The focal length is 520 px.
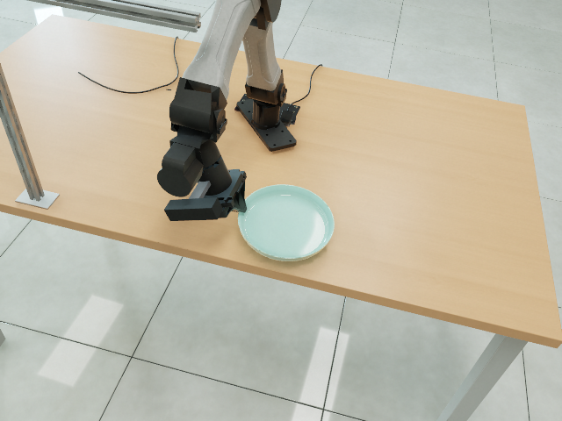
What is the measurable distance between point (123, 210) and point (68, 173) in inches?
6.57

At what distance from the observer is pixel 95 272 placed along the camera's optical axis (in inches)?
71.20

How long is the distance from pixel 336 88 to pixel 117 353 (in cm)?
102.7

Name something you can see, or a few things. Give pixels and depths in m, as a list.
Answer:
- turquoise dish (269, 221): 1.001 m

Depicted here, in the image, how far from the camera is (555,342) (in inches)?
35.13

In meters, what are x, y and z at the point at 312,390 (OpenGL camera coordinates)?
(0.093, -0.540, -1.561)

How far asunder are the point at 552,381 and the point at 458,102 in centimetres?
94.6

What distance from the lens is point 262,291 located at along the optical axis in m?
1.805

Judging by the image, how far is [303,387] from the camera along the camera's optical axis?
1.566 metres

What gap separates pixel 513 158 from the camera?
1241mm

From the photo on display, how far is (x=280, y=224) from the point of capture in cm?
99.8

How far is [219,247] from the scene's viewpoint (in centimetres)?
97.4

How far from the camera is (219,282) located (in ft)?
5.964

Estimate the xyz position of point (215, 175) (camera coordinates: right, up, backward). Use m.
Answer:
(-0.109, 0.058, -0.870)

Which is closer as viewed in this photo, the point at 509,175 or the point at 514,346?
the point at 514,346

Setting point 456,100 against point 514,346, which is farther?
point 456,100

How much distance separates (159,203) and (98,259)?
0.919 m
